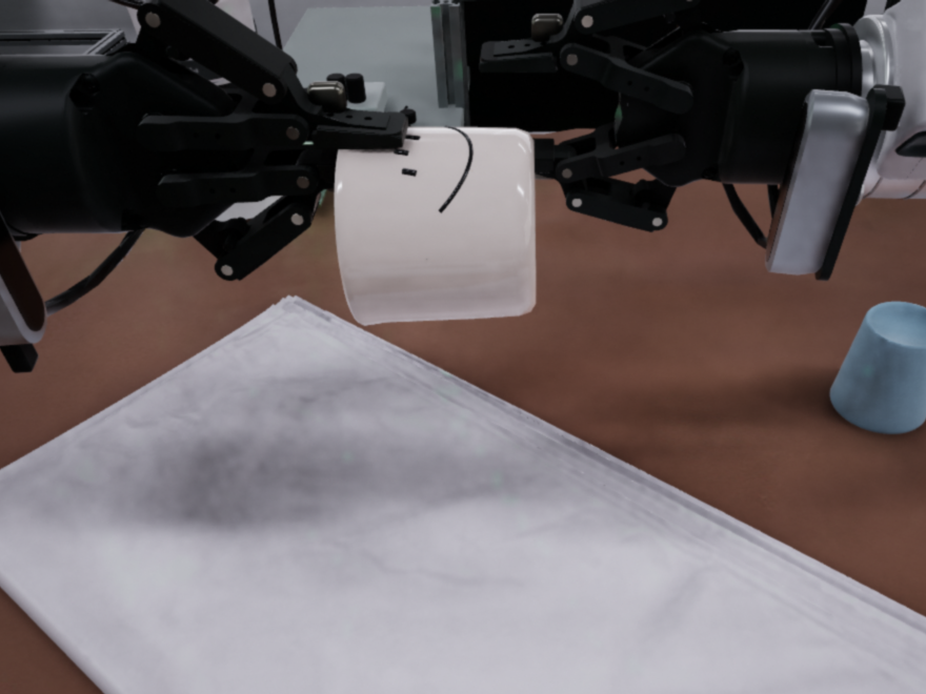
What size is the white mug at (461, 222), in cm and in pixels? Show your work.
Actual span ~ 8.4 cm
Edge pixels: (335, 229), (535, 218)
Apparent span = sqrt((535 - 335)**2 + (229 - 218)**2) = 200 px
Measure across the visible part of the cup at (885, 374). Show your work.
Actual span ~ 10.3 cm
Edge pixels: (870, 430), (905, 302)
Apparent span = sqrt((905 - 870)**2 + (430 - 302)**2) = 133 px
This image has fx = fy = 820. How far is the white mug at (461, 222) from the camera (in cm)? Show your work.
Distance from the camera = focal length * actual span / apparent span = 820 * 8.4 / 200 = 34.4 cm
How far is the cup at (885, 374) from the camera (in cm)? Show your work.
Distance from the camera = focal length * actual span / apparent span = 820 * 10.3 / 133 = 63.5 cm
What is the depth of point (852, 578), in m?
0.549
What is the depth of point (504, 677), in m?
0.487
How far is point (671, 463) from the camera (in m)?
0.630
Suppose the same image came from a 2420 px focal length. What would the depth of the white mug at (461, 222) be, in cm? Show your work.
Distance from the camera = focal length * actual span / apparent span = 2420 * 8.4 / 200 = 101.6 cm
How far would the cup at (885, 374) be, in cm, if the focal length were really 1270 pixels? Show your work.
Distance from the camera = focal length * actual span / apparent span = 1270 * 10.3 / 133 = 98.4 cm
